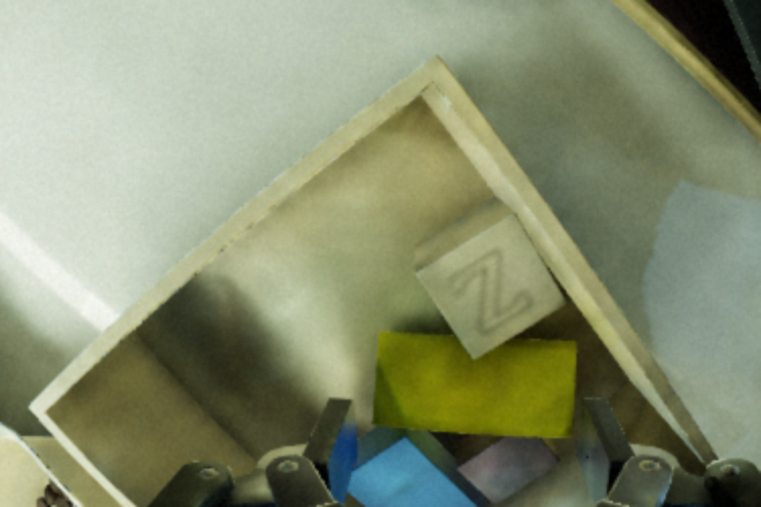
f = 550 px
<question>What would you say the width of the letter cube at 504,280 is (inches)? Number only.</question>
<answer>1.2</answer>
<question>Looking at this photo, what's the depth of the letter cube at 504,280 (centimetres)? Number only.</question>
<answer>14.2</answer>
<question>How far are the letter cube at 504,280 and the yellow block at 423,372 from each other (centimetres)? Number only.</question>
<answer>4.1</answer>
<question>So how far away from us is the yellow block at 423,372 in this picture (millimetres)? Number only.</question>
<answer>159</answer>
